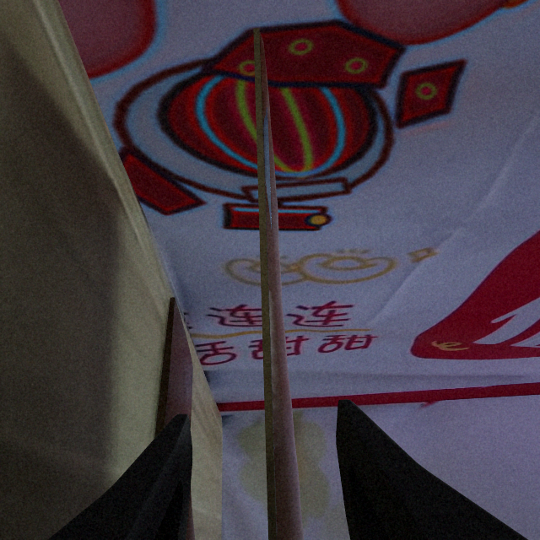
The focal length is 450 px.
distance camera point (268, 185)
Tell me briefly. It's roughly 13.0 centimeters from the lens.
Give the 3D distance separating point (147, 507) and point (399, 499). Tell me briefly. My estimate is 4.0 centimeters.
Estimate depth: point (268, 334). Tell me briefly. Looks like 11.8 centimeters.
